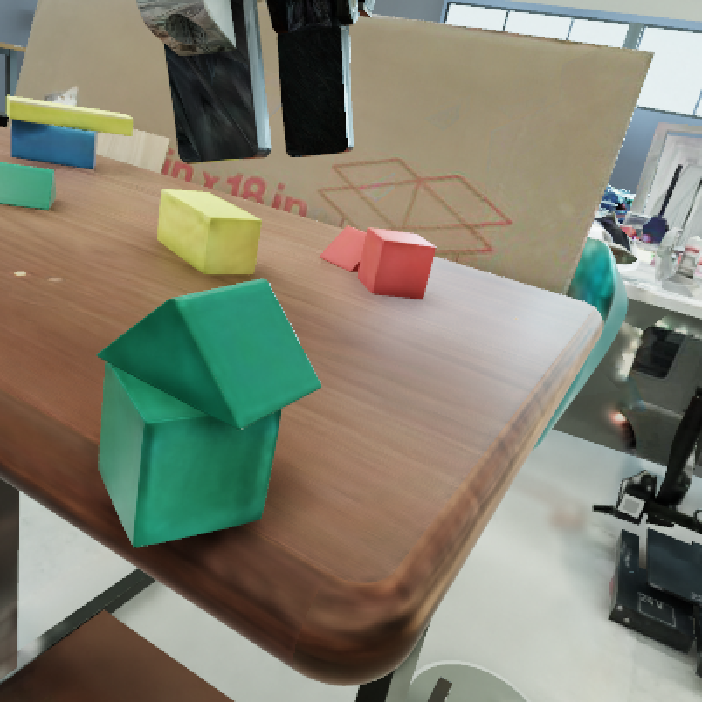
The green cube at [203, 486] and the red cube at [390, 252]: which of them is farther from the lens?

The red cube

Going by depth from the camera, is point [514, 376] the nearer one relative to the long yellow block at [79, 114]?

Yes

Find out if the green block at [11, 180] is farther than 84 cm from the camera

No

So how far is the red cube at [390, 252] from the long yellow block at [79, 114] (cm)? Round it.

About 32 cm

